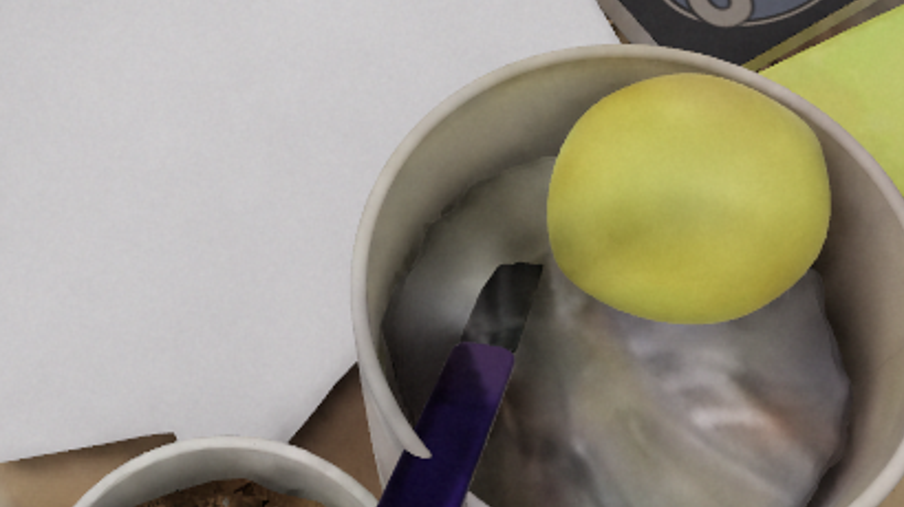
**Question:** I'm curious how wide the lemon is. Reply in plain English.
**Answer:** The breadth of the lemon is about 1.9 inches.

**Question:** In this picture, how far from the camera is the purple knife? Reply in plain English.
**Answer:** In camera coordinates, the purple knife has a depth of 9.0 inches.

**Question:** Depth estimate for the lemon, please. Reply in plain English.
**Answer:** The photo places the lemon at a depth of 9.8 inches.

